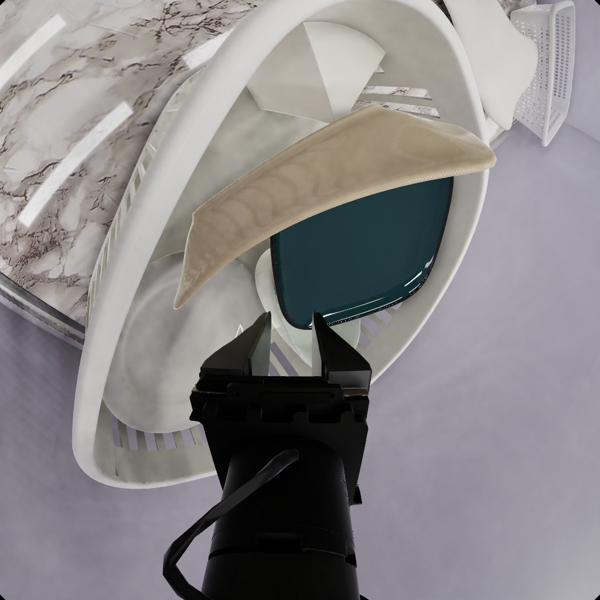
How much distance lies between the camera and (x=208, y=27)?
0.148 meters

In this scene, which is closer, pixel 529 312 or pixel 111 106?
pixel 111 106

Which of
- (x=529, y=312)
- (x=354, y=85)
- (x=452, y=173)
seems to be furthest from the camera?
(x=529, y=312)

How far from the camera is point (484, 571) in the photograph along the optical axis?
0.196 metres

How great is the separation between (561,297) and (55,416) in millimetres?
686

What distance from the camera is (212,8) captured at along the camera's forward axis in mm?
137

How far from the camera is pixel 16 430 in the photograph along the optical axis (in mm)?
146

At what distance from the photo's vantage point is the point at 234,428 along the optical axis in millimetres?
118

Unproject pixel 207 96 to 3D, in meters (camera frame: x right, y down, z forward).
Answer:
(-0.027, -0.060, 0.067)

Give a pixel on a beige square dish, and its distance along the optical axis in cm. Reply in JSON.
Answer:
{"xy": [364, 153], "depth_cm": 10.7}

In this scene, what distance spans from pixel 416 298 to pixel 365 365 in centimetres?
22.3

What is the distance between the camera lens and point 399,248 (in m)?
0.287

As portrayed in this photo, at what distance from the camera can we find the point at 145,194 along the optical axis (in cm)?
7.8

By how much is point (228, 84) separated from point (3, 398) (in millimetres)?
300

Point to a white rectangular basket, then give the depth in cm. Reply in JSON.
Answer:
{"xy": [561, 104], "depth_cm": 43.0}

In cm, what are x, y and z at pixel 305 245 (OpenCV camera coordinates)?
(0.5, -4.6, 24.4)

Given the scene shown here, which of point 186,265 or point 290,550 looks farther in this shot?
point 186,265

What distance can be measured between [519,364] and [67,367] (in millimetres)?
588

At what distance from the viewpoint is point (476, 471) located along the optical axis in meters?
0.276
